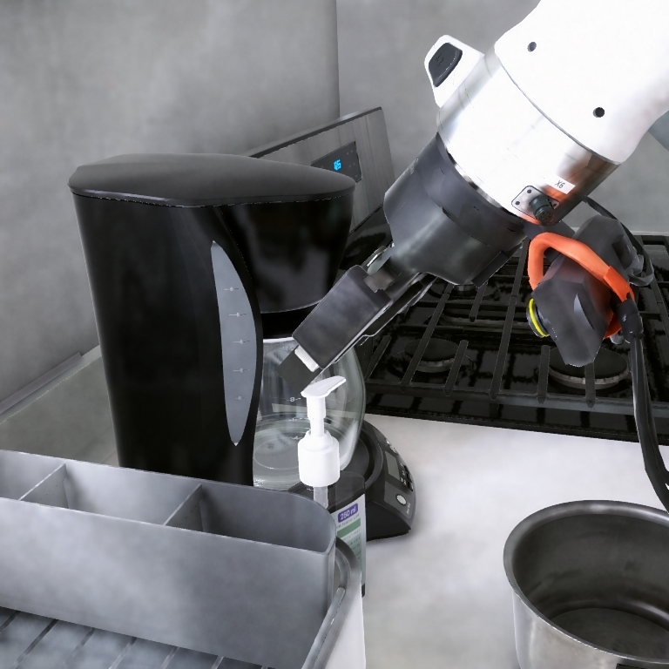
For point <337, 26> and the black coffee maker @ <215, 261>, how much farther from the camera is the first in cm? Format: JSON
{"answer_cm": 102.8}

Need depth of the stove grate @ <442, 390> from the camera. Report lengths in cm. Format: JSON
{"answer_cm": 85.0}

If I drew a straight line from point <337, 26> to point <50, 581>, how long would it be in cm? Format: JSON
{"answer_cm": 134.1}

